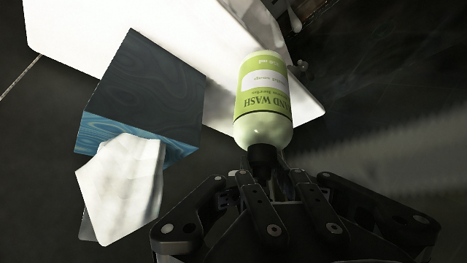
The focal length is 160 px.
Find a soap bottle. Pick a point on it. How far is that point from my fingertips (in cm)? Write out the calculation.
Where the fingertips would meet: pixel (259, 163), depth ~ 17.0 cm
Soap bottle: pixel (263, 94), depth ~ 15.8 cm
Forward = object depth - fingertip depth = 15.8 - 17.0 = -1.2 cm
Right of the fingertips ~ 0.2 cm
Down from the fingertips ~ -6.8 cm
Total distance = sqrt(forward**2 + right**2 + down**2) = sqrt((-1.2)**2 + 0.2**2 + (-6.8)**2) = 6.9 cm
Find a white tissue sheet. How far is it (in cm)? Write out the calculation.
Position in the image: (121, 186)
Opposite edges: (114, 241), (122, 133)
Span in pixels = sqrt((122 - 114)**2 + (241 - 133)**2) = 108 px
Real span ~ 10.0 cm
Depth = focal length * real span / span in pixels = 160 * 10.0 / 108 = 14.8 cm
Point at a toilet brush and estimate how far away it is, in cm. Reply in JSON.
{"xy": [295, 22], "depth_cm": 56.1}
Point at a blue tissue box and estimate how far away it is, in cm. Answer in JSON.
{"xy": [141, 85], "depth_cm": 18.0}
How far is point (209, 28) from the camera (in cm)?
20.5
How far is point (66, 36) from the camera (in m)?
0.21
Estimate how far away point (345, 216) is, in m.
0.11
